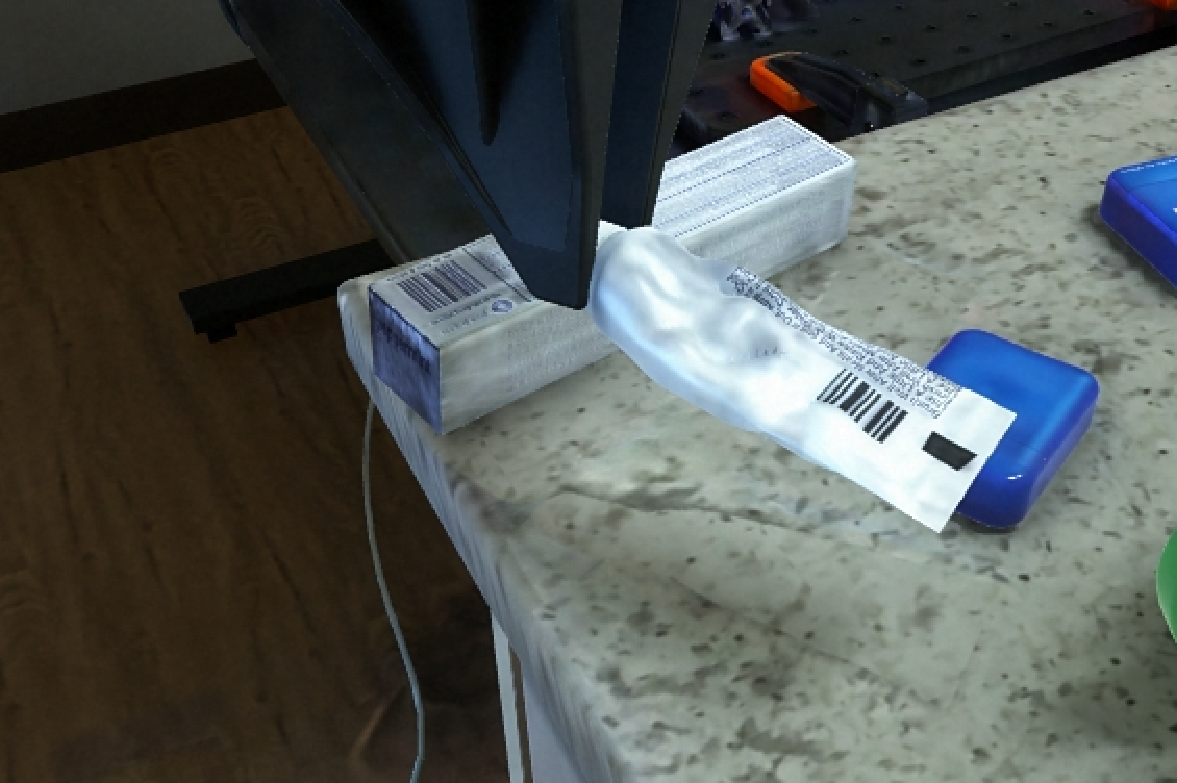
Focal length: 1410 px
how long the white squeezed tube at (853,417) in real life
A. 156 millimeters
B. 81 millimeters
B
